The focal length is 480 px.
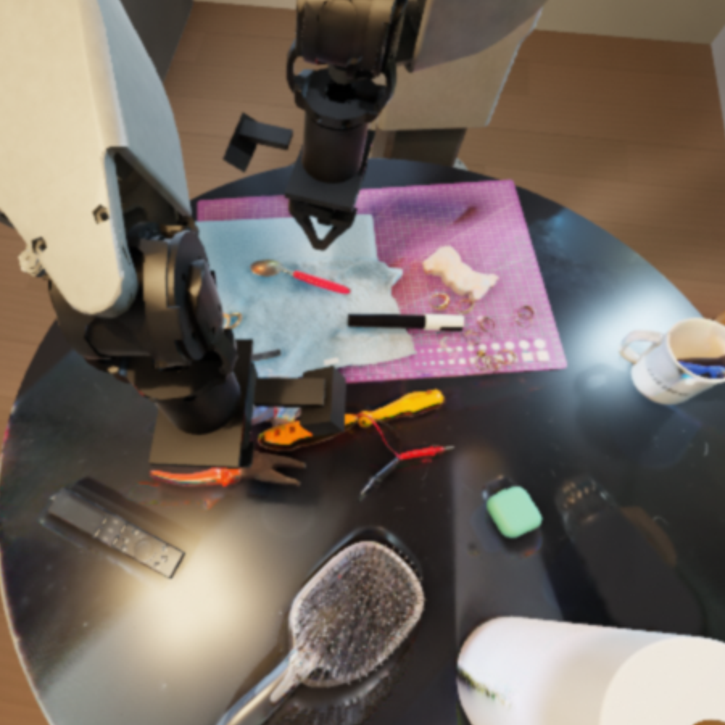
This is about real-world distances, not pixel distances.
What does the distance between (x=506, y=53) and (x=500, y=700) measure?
75.2cm

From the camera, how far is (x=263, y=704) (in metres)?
0.39

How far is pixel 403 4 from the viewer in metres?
0.38

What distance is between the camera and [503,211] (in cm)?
75.1

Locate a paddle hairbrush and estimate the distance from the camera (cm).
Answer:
(376,603), 44.9 cm

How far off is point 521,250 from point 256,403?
512 millimetres

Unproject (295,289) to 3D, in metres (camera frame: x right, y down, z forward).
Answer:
(-0.103, -0.083, 0.640)

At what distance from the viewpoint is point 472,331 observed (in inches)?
25.50

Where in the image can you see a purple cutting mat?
(474, 211)

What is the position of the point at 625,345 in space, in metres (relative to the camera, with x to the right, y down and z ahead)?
(0.284, -0.003, 0.625)

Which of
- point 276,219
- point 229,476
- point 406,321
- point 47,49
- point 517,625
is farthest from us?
point 276,219

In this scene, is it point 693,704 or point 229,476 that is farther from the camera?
point 229,476

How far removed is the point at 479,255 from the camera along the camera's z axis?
708mm

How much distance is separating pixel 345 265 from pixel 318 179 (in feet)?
0.61

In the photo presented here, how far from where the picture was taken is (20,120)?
0.19 m

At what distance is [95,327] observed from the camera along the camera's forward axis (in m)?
0.21

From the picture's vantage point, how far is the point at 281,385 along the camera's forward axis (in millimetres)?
325

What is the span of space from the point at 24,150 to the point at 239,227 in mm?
497

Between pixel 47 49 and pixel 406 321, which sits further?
pixel 406 321
